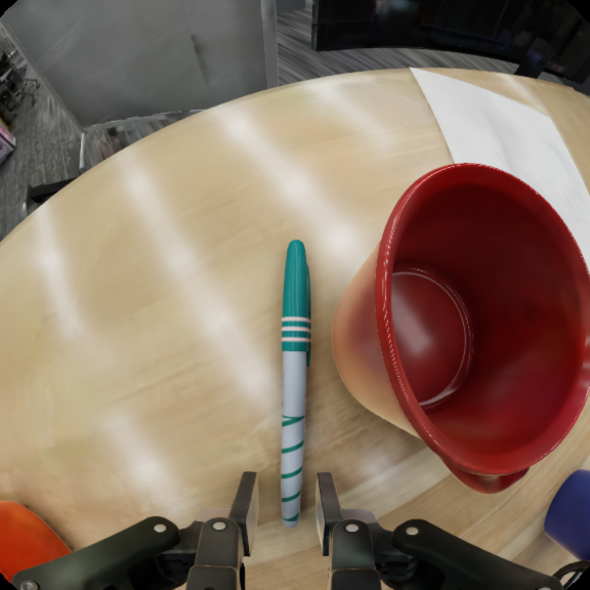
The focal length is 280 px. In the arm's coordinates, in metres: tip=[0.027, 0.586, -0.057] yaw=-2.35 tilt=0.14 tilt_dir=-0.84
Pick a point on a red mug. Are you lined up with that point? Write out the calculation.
Red mug: pixel (443, 366)
Spot straight below the gripper: (287, 483)
Offset right in the picture ≈ 0.078 m
Offset up in the picture ≈ 0.056 m
Picture right, in the arm's axes = (cos(yaw), sin(yaw)) = (cos(-2.35), sin(-2.35)) = (-0.703, -0.711)
Picture up, in the arm's axes = (-sin(yaw), cos(yaw)) = (0.711, -0.703)
Move = offset right × picture right + offset up × picture up = 0.078 × (-0.703, -0.711) + 0.056 × (0.711, -0.703) = (-0.015, -0.095) m
Target = tip + move = (0.027, 0.586) + (-0.015, -0.095) = (0.012, 0.491) m
Distance to move = √((-0.015)² + (-0.095)²) = 0.096 m
Lined up (within 0.02 m)? 0.096 ≥ 0.02, so no
